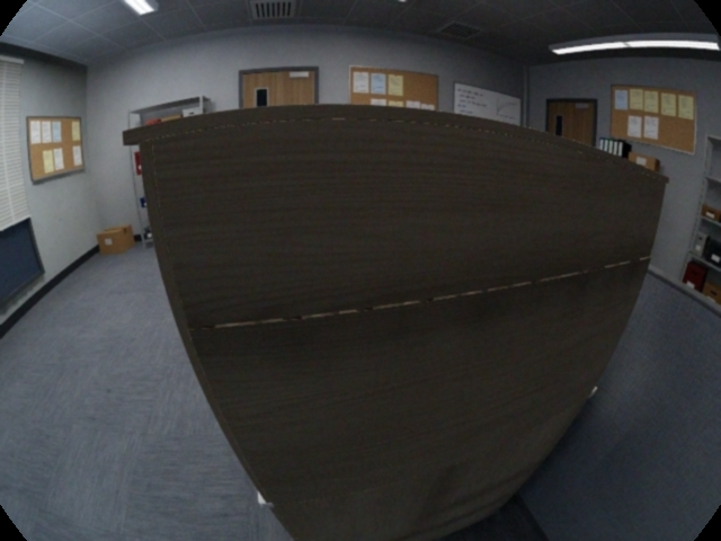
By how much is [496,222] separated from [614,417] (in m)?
0.668

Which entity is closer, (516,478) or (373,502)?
(373,502)

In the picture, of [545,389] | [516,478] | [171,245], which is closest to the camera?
[171,245]

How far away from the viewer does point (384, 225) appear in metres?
0.184

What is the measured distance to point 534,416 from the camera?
0.371 m

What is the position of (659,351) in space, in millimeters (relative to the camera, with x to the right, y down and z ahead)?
(596, 161, 357)

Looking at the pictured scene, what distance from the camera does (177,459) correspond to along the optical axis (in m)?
0.860

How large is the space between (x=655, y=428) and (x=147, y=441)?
5.567 feet

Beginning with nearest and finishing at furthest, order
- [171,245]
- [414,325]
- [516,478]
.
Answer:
[171,245] → [414,325] → [516,478]

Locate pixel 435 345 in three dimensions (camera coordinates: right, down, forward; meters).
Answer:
(0.062, 0.062, 0.234)

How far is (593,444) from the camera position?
1.626 ft

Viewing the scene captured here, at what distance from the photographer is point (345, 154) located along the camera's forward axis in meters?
0.160

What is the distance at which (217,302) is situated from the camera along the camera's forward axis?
0.175 m

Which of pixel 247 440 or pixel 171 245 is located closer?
pixel 171 245

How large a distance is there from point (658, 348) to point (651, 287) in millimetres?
125

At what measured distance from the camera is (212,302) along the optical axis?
0.174m

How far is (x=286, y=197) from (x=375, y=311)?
9.8 cm

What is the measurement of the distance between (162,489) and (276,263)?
3.961 ft

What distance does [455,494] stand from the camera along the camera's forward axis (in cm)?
43.7

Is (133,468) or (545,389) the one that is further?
(133,468)

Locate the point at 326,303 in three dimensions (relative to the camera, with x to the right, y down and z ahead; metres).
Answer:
(-0.023, 0.022, 0.195)

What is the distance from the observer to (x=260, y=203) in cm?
15.8

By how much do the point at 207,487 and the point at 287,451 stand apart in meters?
0.949
